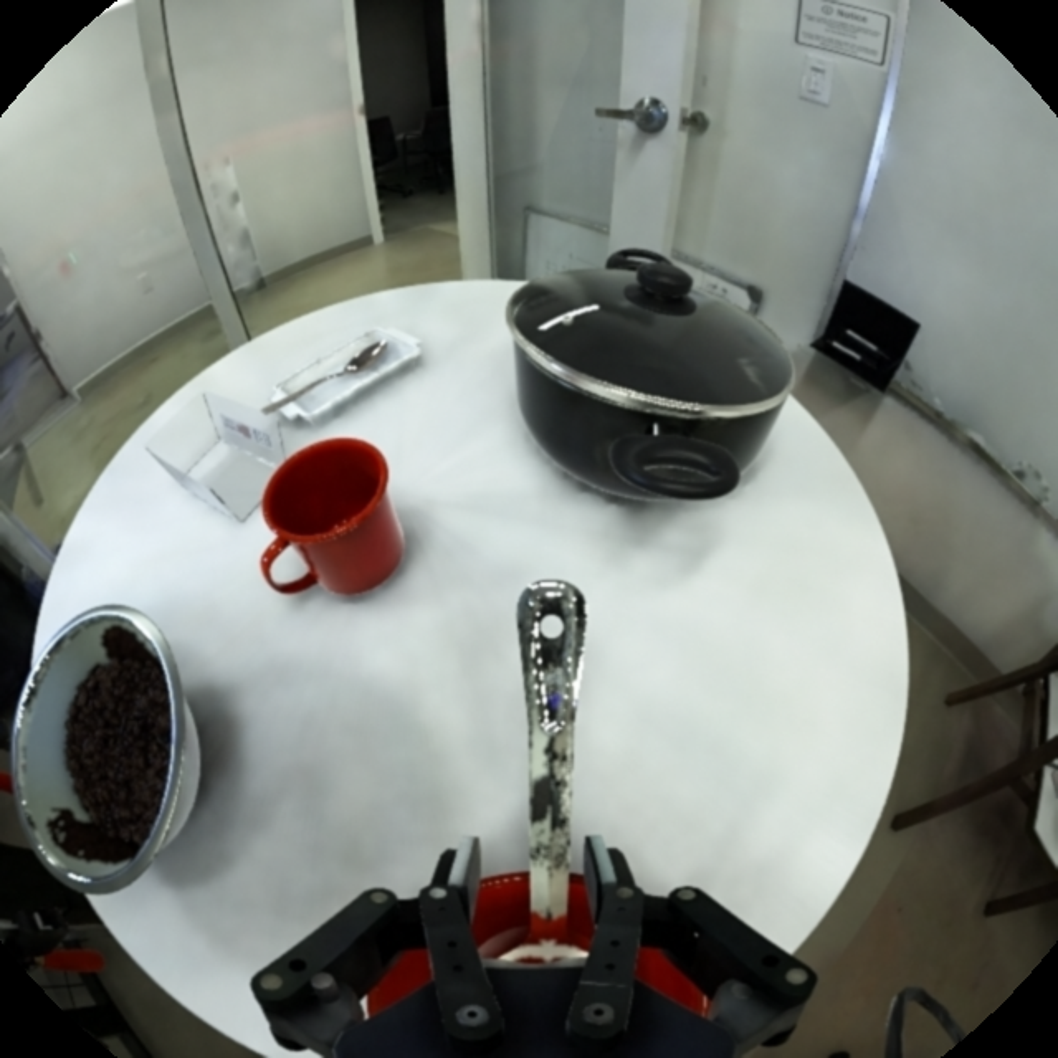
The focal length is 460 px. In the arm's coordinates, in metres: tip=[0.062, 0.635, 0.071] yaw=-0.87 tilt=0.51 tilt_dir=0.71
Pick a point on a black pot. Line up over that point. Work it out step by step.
Black pot: pixel (610, 440)
Where the gripper would land: (532, 849)
Offset right in the picture: about 0.056 m
Offset up in the picture: about 0.250 m
Picture right, in the arm's axes = (cos(yaw), sin(yaw)) = (cos(-0.87), sin(-0.87)) = (0.645, -0.764)
Picture up, in the arm's axes = (-sin(yaw), cos(yaw)) = (0.764, 0.645)
Move = offset right * picture right + offset up * picture up = 0.056 * (0.645, -0.764) + 0.250 * (0.764, 0.645) = (0.227, 0.118) m
New position = tip + move = (0.062, 0.635) + (0.227, 0.118) = (0.289, 0.753) m
Distance to move = sqrt(0.227^2 + 0.118^2) = 0.256 m
Lined up already (within 0.02 m)? 0.256 >= 0.02, so no
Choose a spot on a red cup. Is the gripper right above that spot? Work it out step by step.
Red cup: pixel (329, 490)
Where the gripper would land: (532, 849)
Offset right in the picture: about -0.156 m
Offset up in the picture: about 0.238 m
Picture right, in the arm's axes = (cos(yaw), sin(yaw)) = (cos(-0.87), sin(-0.87)) = (0.645, -0.764)
Picture up, in the arm's axes = (-sin(yaw), cos(yaw)) = (0.764, 0.645)
Move = offset right * picture right + offset up * picture up = -0.156 * (0.645, -0.764) + 0.238 * (0.764, 0.645) = (0.081, 0.273) m
New position = tip + move = (0.062, 0.635) + (0.081, 0.273) = (0.143, 0.908) m
Distance to move = sqrt(0.081^2 + 0.273^2) = 0.285 m
Lined up (within 0.02 m)? 0.285 >= 0.02, so no
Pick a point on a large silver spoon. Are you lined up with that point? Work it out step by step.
Large silver spoon: pixel (549, 726)
Where the gripper would land: (532, 849)
Offset right in the picture: about 0.007 m
Offset up in the picture: about 0.054 m
Picture right, in the arm's axes = (cos(yaw), sin(yaw)) = (cos(-0.87), sin(-0.87)) = (0.645, -0.764)
Picture up, in the arm's axes = (-sin(yaw), cos(yaw)) = (0.764, 0.645)
Move = offset right * picture right + offset up * picture up = 0.007 * (0.645, -0.764) + 0.054 * (0.764, 0.645) = (0.046, 0.029) m
New position = tip + move = (0.062, 0.635) + (0.046, 0.029) = (0.108, 0.664) m
Distance to move = sqrt(0.046^2 + 0.029^2) = 0.054 m
Lined up (within 0.02 m)? 0.054 >= 0.02, so no
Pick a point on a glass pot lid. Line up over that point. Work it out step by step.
Glass pot lid: pixel (713, 359)
Where the gripper would land: (532, 849)
Offset right in the picture: about 0.128 m
Offset up in the picture: about 0.279 m
Picture right, in the arm's axes = (cos(yaw), sin(yaw)) = (cos(-0.87), sin(-0.87)) = (0.645, -0.764)
Picture up, in the arm's axes = (-sin(yaw), cos(yaw)) = (0.764, 0.645)
Move = offset right * picture right + offset up * picture up = 0.128 * (0.645, -0.764) + 0.279 * (0.764, 0.645) = (0.296, 0.082) m
New position = tip + move = (0.062, 0.635) + (0.296, 0.082) = (0.358, 0.717) m
Distance to move = sqrt(0.296^2 + 0.082^2) = 0.307 m
Lined up already (within 0.02 m)? 0.307 >= 0.02, so no
